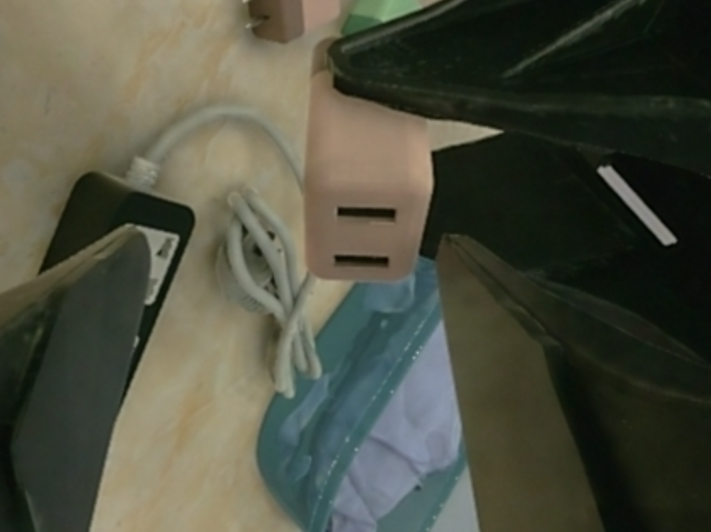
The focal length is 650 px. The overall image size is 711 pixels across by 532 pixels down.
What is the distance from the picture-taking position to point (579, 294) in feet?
0.550

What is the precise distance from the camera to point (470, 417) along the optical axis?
130 millimetres

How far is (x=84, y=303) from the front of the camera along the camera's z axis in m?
0.108

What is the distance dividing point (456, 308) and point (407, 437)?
0.385 m

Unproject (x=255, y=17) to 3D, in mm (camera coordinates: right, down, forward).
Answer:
(-50, -123, 306)

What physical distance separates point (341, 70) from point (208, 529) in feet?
1.386

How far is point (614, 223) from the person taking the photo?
178mm

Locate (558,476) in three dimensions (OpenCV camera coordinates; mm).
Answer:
(25, 25, 87)

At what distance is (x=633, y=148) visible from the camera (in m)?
0.126

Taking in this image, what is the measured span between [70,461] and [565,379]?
7.9 centimetres

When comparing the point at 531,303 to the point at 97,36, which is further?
the point at 97,36

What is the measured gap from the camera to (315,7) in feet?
1.042

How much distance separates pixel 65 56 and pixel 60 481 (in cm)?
19.6

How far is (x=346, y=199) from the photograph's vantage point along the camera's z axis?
0.131 m

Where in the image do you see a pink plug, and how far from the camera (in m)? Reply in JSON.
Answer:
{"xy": [344, 174], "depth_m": 0.127}

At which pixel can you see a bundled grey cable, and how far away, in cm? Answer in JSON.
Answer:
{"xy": [240, 282], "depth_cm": 34.3}

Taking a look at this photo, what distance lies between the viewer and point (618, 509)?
0.251 ft
